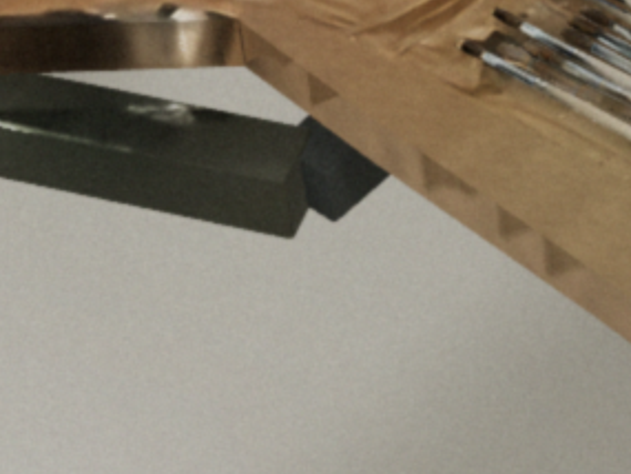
Q1. Please tell me the depth of pixel column 629, row 7 as seen from the camera.
A) 313 cm
B) 611 cm
C) 160 cm
D) 82 cm
A1. C)

Q2. For this image, is pixel column 605, row 38 less than 100 cm away from the camera?
A) Yes
B) No
A2. B)

Q3. From where this photo was taken, how far away is pixel column 629, row 114?
A) 43 cm
B) 82 cm
C) 155 cm
D) 294 cm
A3. C)

Q4. Tell me the distance from the viewpoint to pixel column 592, row 40.
A) 93 cm
B) 55 cm
C) 159 cm
D) 270 cm
A4. C)

Q5. Depth of pixel column 505, row 21 from the viewer?
A) 762 cm
B) 160 cm
C) 349 cm
A5. B)

